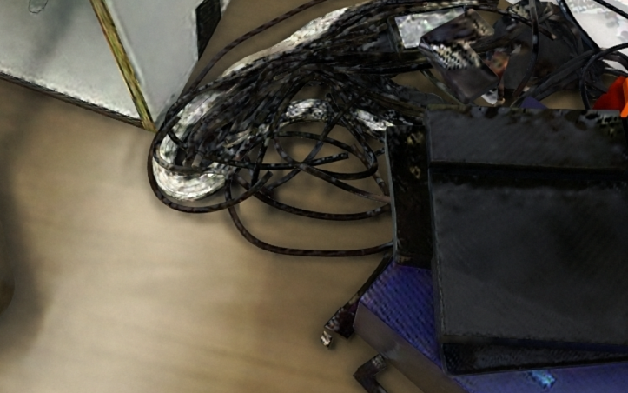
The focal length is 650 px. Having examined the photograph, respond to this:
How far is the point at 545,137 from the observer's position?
40.1cm

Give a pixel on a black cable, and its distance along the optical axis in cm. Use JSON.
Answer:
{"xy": [363, 379], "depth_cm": 45.0}

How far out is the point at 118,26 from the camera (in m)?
0.41

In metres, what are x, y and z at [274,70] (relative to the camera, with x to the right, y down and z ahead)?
(-0.032, -0.103, 0.526)

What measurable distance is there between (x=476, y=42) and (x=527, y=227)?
0.17m

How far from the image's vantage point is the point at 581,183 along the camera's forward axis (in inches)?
15.31

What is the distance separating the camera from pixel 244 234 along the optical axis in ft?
1.61

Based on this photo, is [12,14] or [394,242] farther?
[12,14]

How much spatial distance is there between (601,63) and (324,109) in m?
0.24

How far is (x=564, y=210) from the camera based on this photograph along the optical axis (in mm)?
381

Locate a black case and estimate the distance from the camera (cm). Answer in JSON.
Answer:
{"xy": [604, 260], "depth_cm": 37.0}

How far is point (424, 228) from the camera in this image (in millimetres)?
389

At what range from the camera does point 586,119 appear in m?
0.41

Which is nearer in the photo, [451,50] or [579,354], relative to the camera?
[579,354]

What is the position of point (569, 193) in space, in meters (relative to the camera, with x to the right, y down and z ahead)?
(0.151, -0.002, 0.386)

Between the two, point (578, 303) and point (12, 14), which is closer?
point (578, 303)

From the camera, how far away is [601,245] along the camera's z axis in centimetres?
37.3

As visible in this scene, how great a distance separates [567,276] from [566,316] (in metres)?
0.02

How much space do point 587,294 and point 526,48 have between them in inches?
10.43
